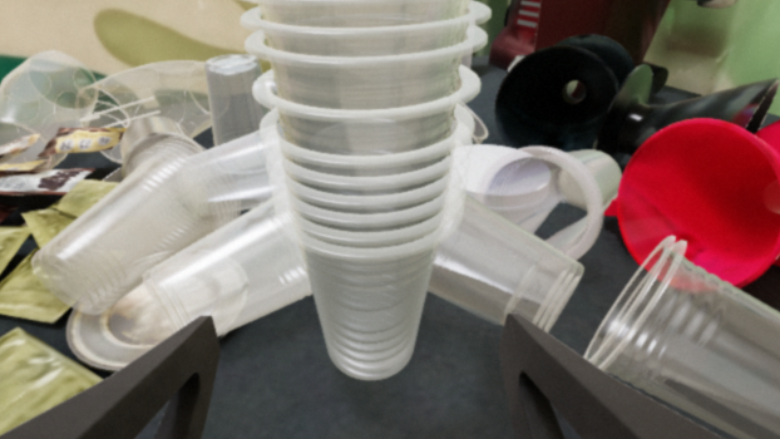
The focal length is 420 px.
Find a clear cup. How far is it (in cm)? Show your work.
Position in the image: (709, 335)
Endpoints: (710, 423), (768, 306)
Apparent span = √((768 - 710)² + (423 - 306)²) = 131 px
True span ≈ 4.7 cm
Depth = focal length × true span / apparent span = 420 × 4.7 / 131 = 15.1 cm
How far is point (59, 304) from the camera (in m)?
0.223
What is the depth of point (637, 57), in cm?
47.6
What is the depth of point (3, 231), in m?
0.255
